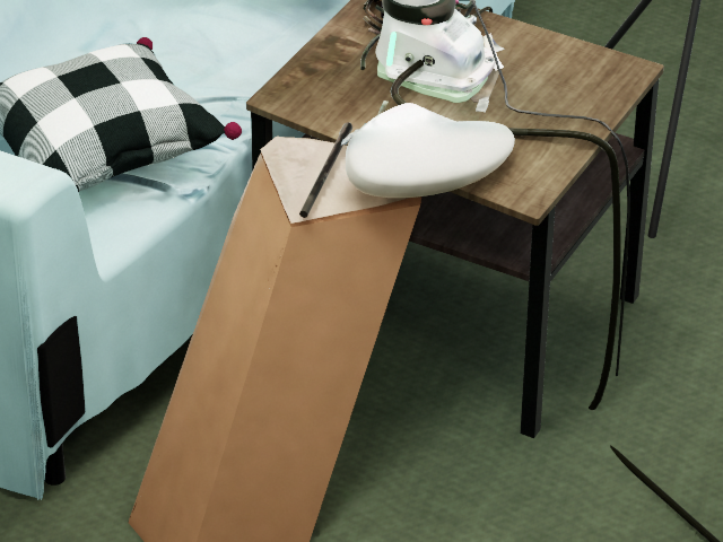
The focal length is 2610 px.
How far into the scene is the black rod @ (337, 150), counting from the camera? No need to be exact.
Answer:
The depth is 15 feet.
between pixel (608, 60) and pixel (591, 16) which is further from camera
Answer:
The more distant is pixel (591, 16).
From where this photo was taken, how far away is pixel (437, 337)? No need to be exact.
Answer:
Maybe 17 feet.
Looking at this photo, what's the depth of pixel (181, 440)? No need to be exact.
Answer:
15 feet.
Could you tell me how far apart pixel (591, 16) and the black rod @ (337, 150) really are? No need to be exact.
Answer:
About 5 feet.
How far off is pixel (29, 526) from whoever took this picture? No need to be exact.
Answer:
Somewhere near 16 feet.
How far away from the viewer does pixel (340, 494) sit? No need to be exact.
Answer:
Around 16 feet.
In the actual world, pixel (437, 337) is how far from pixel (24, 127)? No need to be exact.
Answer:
It's about 3 feet.
